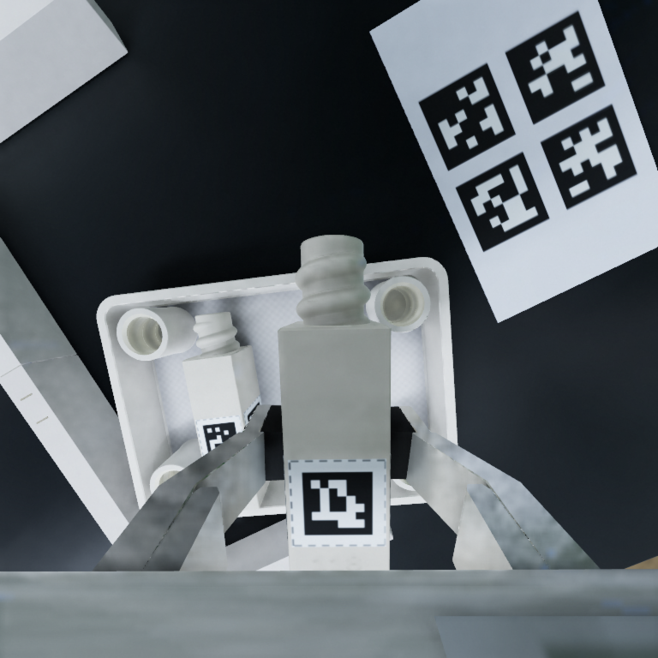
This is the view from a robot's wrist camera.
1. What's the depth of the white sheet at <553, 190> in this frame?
14 centimetres
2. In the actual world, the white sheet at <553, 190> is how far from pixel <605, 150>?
4 centimetres
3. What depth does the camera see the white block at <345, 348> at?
5 centimetres
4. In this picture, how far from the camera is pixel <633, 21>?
13 centimetres
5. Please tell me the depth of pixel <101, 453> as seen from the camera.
14 centimetres
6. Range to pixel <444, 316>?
12 centimetres
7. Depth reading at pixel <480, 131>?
13 centimetres
